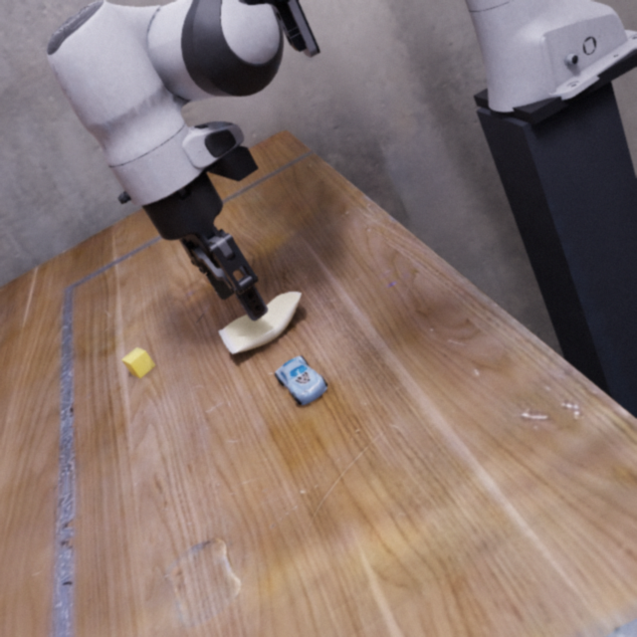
Find the depth of the toy car at pixel (306, 386). Use cm.
=> Relative to the camera, the toy car at pixel (306, 386) sits at a depth of 73.3cm.
Let me check the distance from the yellow block at pixel (135, 359) to the toy car at pixel (306, 386). Use cm.
=> The actual distance between the yellow block at pixel (135, 359) and the toy car at pixel (306, 386) is close to 28.2cm.
What is the direct line distance between the spot at (139, 92) and the spot at (551, 208), in cm?
=> The estimated distance from the spot at (551, 208) to the spot at (139, 92) is 64.0cm.
Work out which of the spot at (551, 208) and the yellow block at pixel (135, 359) is closer to the camera.
=> Between the spot at (551, 208) and the yellow block at pixel (135, 359), the one that comes first in depth is the yellow block at pixel (135, 359).
Depth reading at the spot at (37, 150), in cm?
=> In this image, the depth of the spot at (37, 150) is roughly 144.2cm.
If you measured straight from the spot at (37, 150) to the spot at (6, 392) with a ruler, what would you get, in cm?
=> The vector from the spot at (37, 150) to the spot at (6, 392) has a length of 56.3cm.
Depth estimate for the spot at (139, 92), please. Use cm.
=> Relative to the camera, the spot at (139, 92) sits at a depth of 71.4cm.
